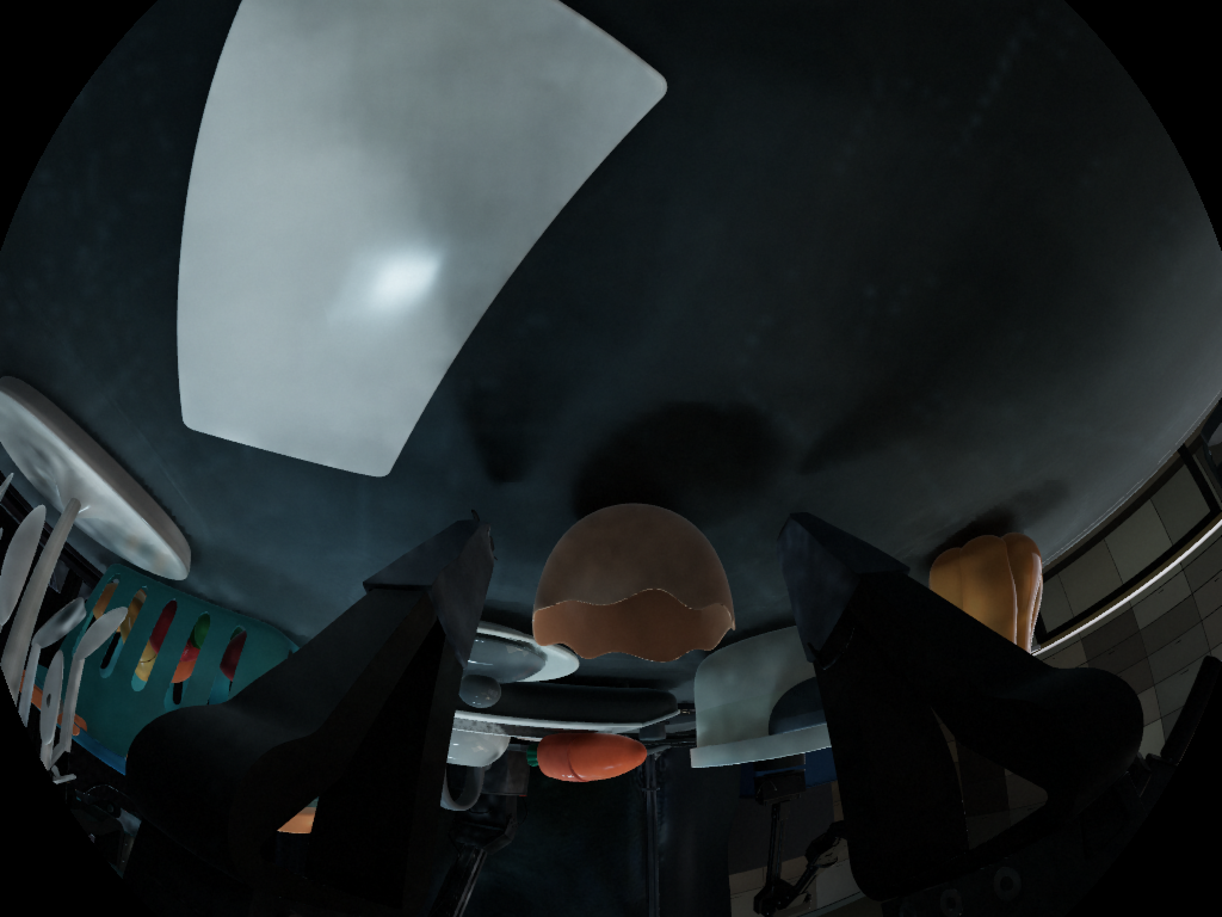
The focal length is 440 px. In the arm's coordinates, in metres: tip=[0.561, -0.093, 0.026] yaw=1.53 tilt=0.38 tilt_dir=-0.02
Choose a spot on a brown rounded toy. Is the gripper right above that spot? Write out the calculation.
Brown rounded toy: at (649, 609)
Where the gripper would land: (634, 507)
Offset right in the image ≈ 0.004 m
Offset up in the image ≈ -0.028 m
Image right, in the arm's axes = (cos(yaw), sin(yaw)) = (cos(1.53), sin(1.53)) = (0.041, 0.999)
Image up, in the arm's axes = (-sin(yaw), cos(yaw)) = (-0.999, 0.041)
Move = offset right × image right + offset up × image up = 0.004 × (0.041, 0.999) + (-0.028) × (-0.999, 0.041) = (0.028, 0.003) m
New position = tip + move = (0.561, -0.093) + (0.028, 0.003) = (0.589, -0.090) m
Distance to move = √(0.028² + 0.003²) = 0.028 m
Lined up (within 0.02 m)? 0.028 ≥ 0.02, so no
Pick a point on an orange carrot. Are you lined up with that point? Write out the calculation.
Orange carrot: at (551, 746)
Where the gripper would land: (634, 507)
Offset right in the image ≈ -0.044 m
Offset up in the image ≈ -0.214 m
Image right, in the arm's axes = (cos(yaw), sin(yaw)) = (cos(1.53), sin(1.53)) = (0.041, 0.999)
Image up, in the arm's axes = (-sin(yaw), cos(yaw)) = (-0.999, 0.041)
Move = offset right × image right + offset up × image up = -0.044 × (0.041, 0.999) + (-0.214) × (-0.999, 0.041) = (0.212, -0.053) m
New position = tip + move = (0.561, -0.093) + (0.212, -0.053) = (0.773, -0.146) m
Distance to move = √(0.212² + (-0.053)²) = 0.219 m
Lined up (within 0.02 m)? 0.219 ≥ 0.02, so no
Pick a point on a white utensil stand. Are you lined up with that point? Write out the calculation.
White utensil stand: at (133, 522)
Where the gripper would land: (634, 507)
Offset right in the image ≈ -0.204 m
Offset up in the image ≈ -0.014 m
Image right, in the arm's axes = (cos(yaw), sin(yaw)) = (cos(1.53), sin(1.53)) = (0.041, 0.999)
Image up, in the arm's axes = (-sin(yaw), cos(yaw)) = (-0.999, 0.041)
Move = offset right × image right + offset up × image up = -0.204 × (0.041, 0.999) + (-0.014) × (-0.999, 0.041) = (0.006, -0.204) m
New position = tip + move = (0.561, -0.093) + (0.006, -0.204) = (0.567, -0.297) m
Distance to move = √(0.006² + (-0.204)²) = 0.204 m
Lined up (within 0.02 m)? 0.204 ≥ 0.02, so no
